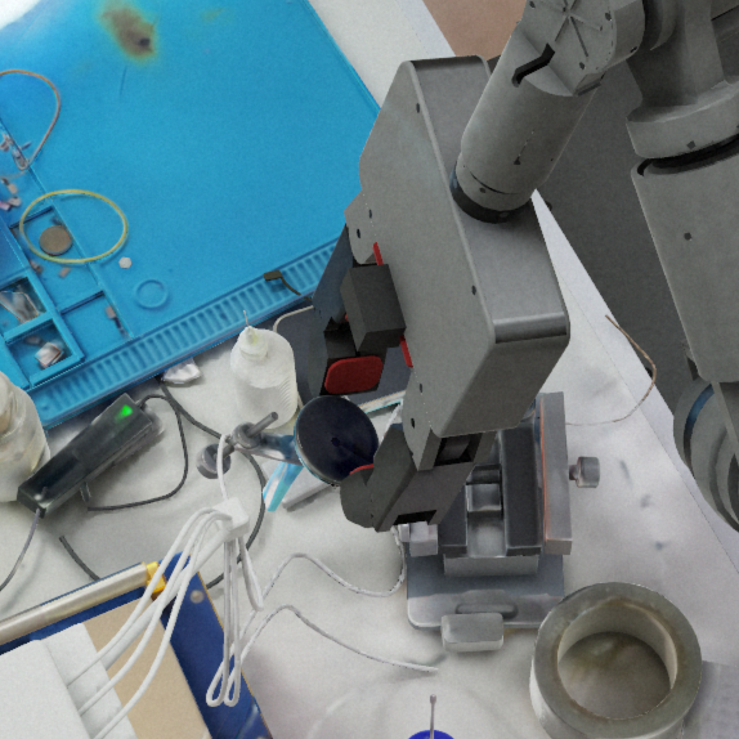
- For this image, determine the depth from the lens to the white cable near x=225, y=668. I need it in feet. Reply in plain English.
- It's roughly 4.6 ft from the lens.
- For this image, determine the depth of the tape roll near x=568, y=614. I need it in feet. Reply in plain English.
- It's roughly 5.3 ft from the lens.
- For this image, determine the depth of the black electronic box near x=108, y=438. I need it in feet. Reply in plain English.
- It's roughly 5.6 ft from the lens.
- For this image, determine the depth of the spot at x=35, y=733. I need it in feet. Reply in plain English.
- It's roughly 3.8 ft from the lens.
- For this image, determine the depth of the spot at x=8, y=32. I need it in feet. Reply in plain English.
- It's roughly 6.1 ft from the lens.
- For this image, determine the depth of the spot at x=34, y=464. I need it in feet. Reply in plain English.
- It's roughly 5.5 ft from the lens.
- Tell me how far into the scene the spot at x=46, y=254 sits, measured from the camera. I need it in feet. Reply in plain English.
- It's roughly 5.8 ft from the lens.
